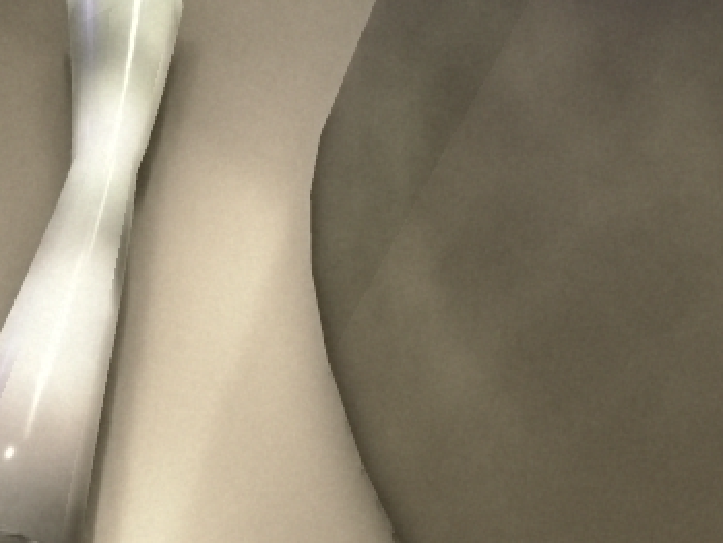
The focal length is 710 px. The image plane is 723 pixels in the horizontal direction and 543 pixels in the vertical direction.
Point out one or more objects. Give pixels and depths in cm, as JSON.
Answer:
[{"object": "small white utensil", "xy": [19, 502], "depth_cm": 4.7}]

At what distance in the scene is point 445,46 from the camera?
0.059 m

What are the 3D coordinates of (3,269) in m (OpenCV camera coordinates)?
(-0.041, -0.001, 0.075)

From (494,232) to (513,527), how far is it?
24 millimetres

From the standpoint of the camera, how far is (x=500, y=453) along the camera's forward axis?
0.054 meters

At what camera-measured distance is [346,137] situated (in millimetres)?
83

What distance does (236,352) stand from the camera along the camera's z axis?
7.8 cm

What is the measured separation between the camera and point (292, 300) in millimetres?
86

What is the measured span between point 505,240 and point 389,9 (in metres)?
0.037

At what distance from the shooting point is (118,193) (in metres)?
0.074

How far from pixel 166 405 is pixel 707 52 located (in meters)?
0.060

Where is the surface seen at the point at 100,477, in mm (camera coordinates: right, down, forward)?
(-26, 20, 64)

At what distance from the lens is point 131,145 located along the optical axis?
7.9cm

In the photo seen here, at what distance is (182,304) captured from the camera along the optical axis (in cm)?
8.0
